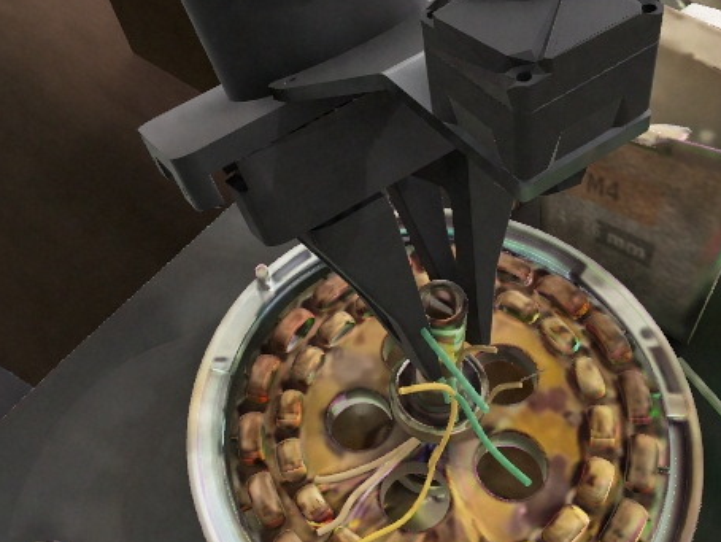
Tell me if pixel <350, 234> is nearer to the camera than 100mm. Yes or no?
no
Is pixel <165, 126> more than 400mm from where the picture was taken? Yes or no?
no
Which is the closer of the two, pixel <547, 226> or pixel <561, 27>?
Pretty sure it's pixel <561, 27>.
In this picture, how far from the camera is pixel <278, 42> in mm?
167mm, roughly.
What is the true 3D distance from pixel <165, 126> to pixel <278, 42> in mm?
45mm
